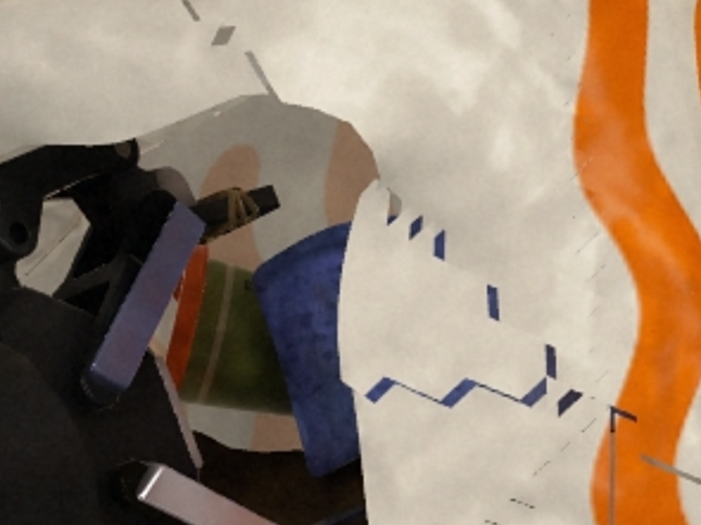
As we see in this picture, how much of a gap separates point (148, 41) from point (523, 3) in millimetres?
81

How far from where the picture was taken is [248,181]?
64.1cm

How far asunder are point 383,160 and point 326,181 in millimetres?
209

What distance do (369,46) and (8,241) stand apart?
112mm

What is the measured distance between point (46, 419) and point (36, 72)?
3.02 inches

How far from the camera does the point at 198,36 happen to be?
0.438 metres

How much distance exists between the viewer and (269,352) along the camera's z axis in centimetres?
59.7

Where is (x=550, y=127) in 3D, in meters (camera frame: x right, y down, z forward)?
(0.043, -0.029, 0.439)

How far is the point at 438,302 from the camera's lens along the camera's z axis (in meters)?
0.444

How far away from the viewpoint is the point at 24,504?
0.445 m

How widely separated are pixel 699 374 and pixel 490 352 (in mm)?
46

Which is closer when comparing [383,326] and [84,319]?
[383,326]

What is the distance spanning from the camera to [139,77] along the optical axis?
1.459 ft

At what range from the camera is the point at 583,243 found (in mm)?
441

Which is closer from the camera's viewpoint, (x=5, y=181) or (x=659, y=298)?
(x=659, y=298)

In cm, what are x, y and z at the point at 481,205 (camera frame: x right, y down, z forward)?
(2.8, -1.2, 43.8)

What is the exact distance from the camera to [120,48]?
44.5cm

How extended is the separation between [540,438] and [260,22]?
10.9 cm

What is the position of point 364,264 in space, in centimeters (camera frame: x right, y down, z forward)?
(0.3, 0.1, 44.4)

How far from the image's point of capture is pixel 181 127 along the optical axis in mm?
555

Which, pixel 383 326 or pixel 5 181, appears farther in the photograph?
pixel 5 181
